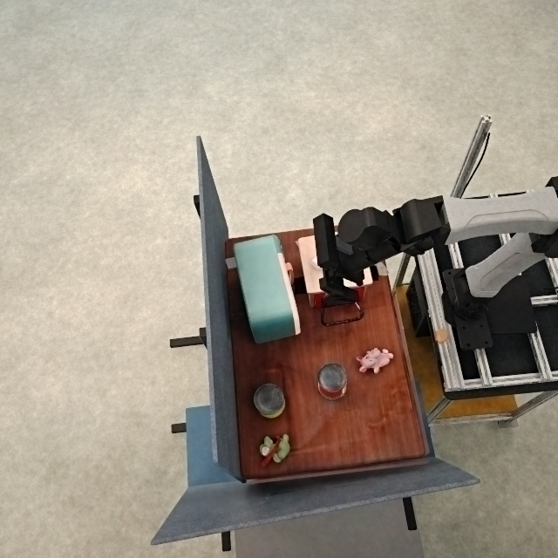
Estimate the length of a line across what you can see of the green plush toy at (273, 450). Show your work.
Real size ≈ 6.2 cm
Endpoints: (260, 452), (289, 448)
Apparent size = √((289 - 260)² + (452 - 448)²) = 29 px
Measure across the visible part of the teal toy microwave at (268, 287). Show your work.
Real size ≈ 23.2 cm
Endpoints: (258, 238), (280, 338)
Apparent size = √((280 - 258)² + (338 - 238)²) = 102 px
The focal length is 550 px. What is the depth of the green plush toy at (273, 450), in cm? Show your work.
Distance = focal length × real size / apparent size = 550 × 6.2 / 29 = 117.6 cm
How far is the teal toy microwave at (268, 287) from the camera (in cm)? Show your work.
Distance = focal length × real size / apparent size = 550 × 23.2 / 102 = 125.1 cm
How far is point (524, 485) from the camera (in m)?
1.729
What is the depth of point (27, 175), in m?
2.377
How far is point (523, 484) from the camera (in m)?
1.730
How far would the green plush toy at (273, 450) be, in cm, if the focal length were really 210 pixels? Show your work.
Distance = focal length × real size / apparent size = 210 × 6.2 / 29 = 44.9 cm
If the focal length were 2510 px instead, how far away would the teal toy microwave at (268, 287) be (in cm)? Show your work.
Distance = focal length × real size / apparent size = 2510 × 23.2 / 102 = 570.9 cm
